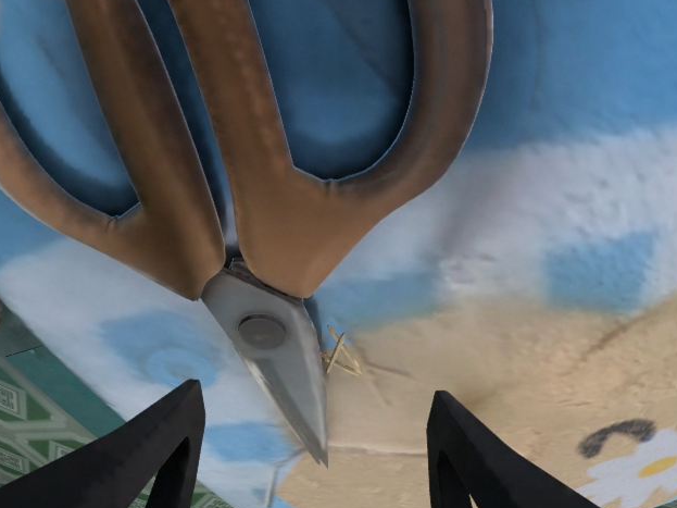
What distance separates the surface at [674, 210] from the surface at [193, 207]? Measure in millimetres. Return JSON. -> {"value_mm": 130}
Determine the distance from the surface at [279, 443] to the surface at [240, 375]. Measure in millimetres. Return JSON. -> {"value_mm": 52}
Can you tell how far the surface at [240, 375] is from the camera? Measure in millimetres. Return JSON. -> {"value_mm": 161}
